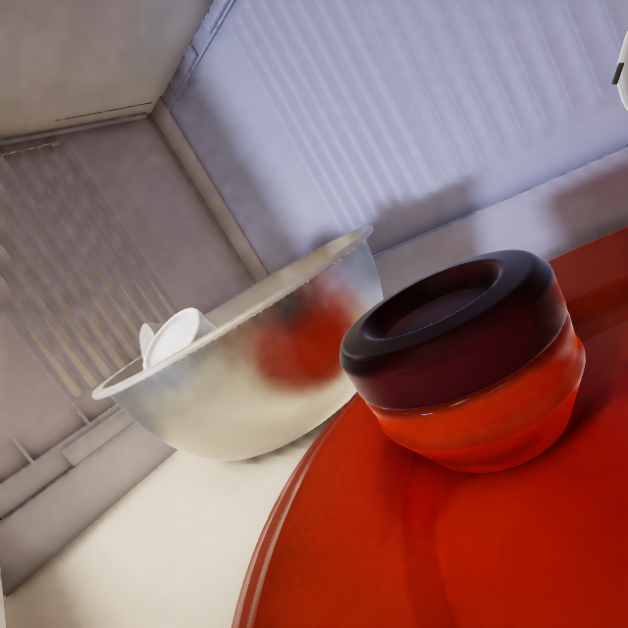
Q: How much farther from the camera is the spot at pixel 334,323 than the dark round lid located at 394,364?
a: 124 millimeters
b: 195 millimeters
c: 79 millimeters
A: c: 79 millimeters
Q: What's the range from the camera to the red round container located at 549,382?
a: 408 millimeters
b: 95 millimeters
c: 154 millimeters
d: 251 millimeters
A: b: 95 millimeters
Q: Tell me the distance from the camera to the bowl located at 302,379.
a: 173 millimeters
b: 541 millimeters
c: 306 millimeters
A: a: 173 millimeters
Q: Which is more close to camera, the spot at pixel 267,264 or the spot at pixel 172,383?
a: the spot at pixel 172,383
b: the spot at pixel 267,264
A: a: the spot at pixel 172,383
Q: Estimate the distance between the camera and the spot at pixel 148,111.
a: 354 millimeters
b: 161 millimeters
A: a: 354 millimeters
